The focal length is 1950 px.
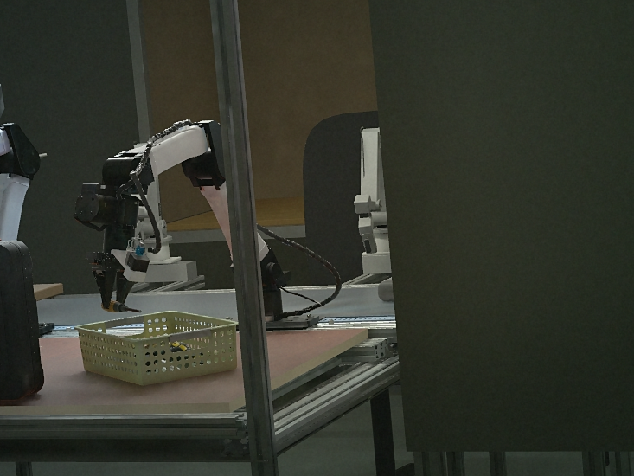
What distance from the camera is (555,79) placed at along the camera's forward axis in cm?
287.5

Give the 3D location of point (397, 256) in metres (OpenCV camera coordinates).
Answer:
(0.124, 0.029, 2.999)

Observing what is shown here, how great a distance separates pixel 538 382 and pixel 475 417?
116 mm

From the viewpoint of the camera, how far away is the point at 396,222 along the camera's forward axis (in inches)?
117.81

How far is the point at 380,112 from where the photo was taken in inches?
117.29

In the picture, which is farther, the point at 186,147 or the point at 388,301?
the point at 388,301

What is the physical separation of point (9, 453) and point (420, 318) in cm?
81.9

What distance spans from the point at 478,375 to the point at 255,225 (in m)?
0.437

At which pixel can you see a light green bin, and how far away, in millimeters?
[215,359], 3579 millimeters

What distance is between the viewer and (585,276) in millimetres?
2897

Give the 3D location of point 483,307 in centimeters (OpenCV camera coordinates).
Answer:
(25.3, 10.6, 296.0)

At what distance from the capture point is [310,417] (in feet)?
10.865

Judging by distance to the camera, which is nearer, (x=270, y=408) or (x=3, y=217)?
(x=270, y=408)

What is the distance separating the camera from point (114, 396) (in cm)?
333.9

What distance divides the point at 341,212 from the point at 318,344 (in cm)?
181.9

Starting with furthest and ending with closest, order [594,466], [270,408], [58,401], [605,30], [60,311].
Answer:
[60,311], [594,466], [58,401], [270,408], [605,30]

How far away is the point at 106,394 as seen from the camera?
11.055ft

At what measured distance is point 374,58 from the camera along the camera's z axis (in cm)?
297.1
